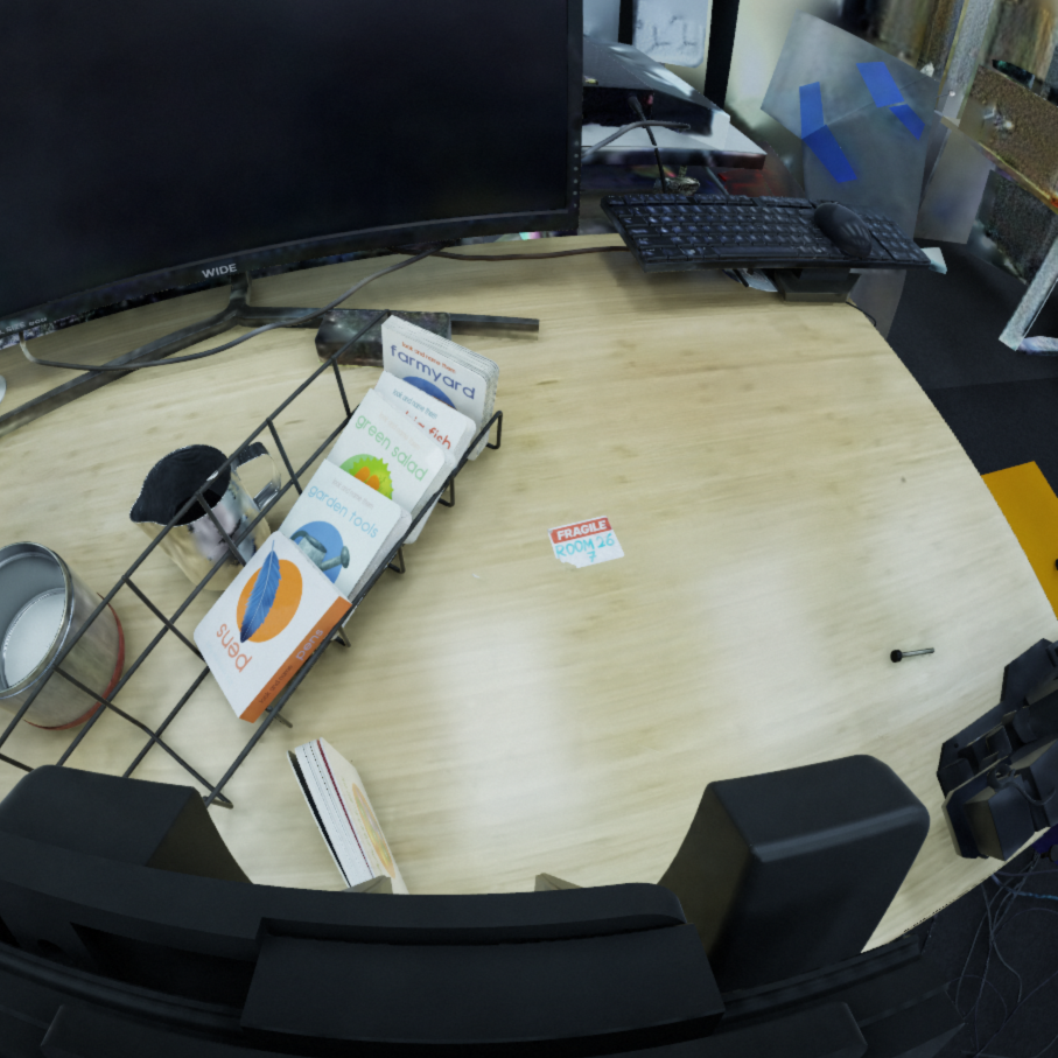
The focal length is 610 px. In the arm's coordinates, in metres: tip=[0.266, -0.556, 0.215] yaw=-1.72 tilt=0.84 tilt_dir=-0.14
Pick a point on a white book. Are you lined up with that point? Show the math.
White book: at (348, 813)
Where the gripper would land, going straight down: (471, 877)
Offset right in the image: about -0.054 m
Offset up in the image: about 0.031 m
Image right, in the arm's axes = (cos(yaw), sin(yaw)) = (cos(-1.72), sin(-1.72)) = (-0.149, -0.989)
Image up, in the arm's axes = (-sin(yaw), cos(yaw)) = (0.989, -0.149)
Move = offset right * image right + offset up * image up = -0.054 * (-0.149, -0.989) + 0.031 * (0.989, -0.149) = (0.039, 0.049) m
Target = tip + move = (0.266, -0.556) + (0.039, 0.049) = (0.305, -0.507) m
Length of the move = sqrt(0.039^2 + 0.049^2) = 0.063 m
Lined up (within 0.02 m)? 0.063 >= 0.02, so no
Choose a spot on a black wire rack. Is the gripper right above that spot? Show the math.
Black wire rack: at (271, 716)
Where the gripper would land, going straight down: (471, 877)
Offset right in the image: about -0.111 m
Offset up in the image: about 0.090 m
Image right, in the arm's axes = (cos(yaw), sin(yaw)) = (cos(-1.72), sin(-1.72)) = (-0.149, -0.989)
Image up, in the arm's axes = (-sin(yaw), cos(yaw)) = (0.989, -0.149)
Move = offset right * image right + offset up * image up = -0.111 * (-0.149, -0.989) + 0.090 * (0.989, -0.149) = (0.106, 0.096) m
Target = tip + move = (0.266, -0.556) + (0.106, 0.096) = (0.372, -0.460) m
Length of the move = sqrt(0.106^2 + 0.096^2) = 0.143 m
Lined up (within 0.02 m)? 0.143 >= 0.02, so no
